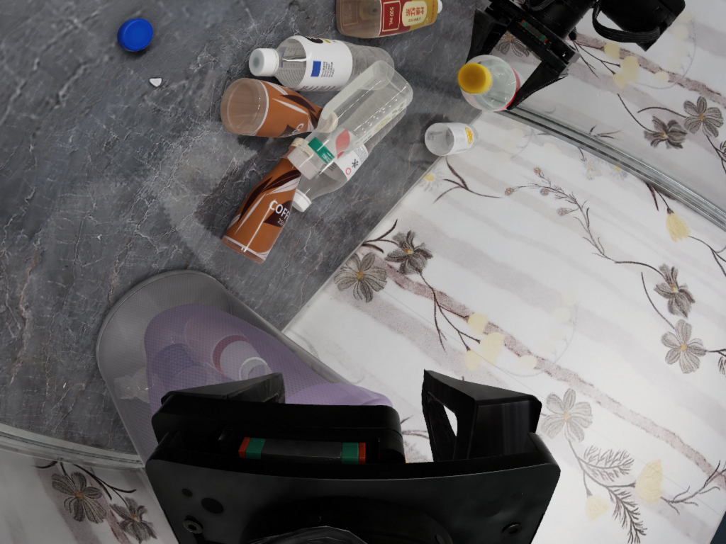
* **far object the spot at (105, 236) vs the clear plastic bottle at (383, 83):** the clear plastic bottle at (383, 83)
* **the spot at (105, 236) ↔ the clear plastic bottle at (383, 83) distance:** 34 centimeters
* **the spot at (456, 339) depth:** 65 centimeters
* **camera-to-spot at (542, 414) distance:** 56 centimeters
